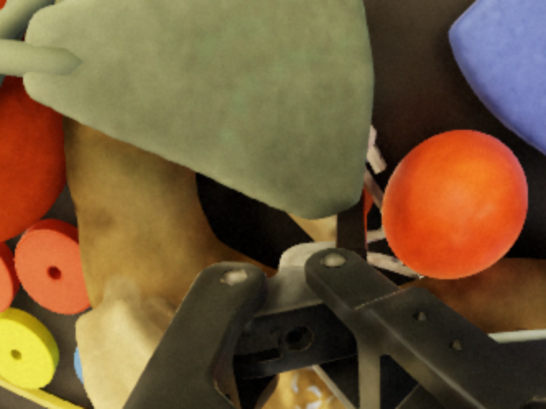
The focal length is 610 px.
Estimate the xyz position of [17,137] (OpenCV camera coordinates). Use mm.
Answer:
(-66, -15, 147)

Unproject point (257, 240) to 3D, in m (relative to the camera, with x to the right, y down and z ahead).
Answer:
(-0.006, 0.013, 0.215)

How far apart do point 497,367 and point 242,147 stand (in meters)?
0.074

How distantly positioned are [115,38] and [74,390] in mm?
190

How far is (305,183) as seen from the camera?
0.138 m

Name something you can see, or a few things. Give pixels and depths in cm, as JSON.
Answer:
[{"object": "red ball", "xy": [481, 207], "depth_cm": 14.7}, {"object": "yellow disc", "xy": [15, 335], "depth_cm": 23.8}]

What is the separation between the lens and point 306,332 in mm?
122

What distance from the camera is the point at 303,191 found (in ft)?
0.454

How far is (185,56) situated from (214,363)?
0.065 metres

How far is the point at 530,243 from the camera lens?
0.203m

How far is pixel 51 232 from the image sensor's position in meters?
0.214

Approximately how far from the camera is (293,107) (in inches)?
5.35

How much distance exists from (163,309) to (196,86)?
0.069 metres

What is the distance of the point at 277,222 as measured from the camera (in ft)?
0.694

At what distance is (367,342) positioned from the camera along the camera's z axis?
99 mm
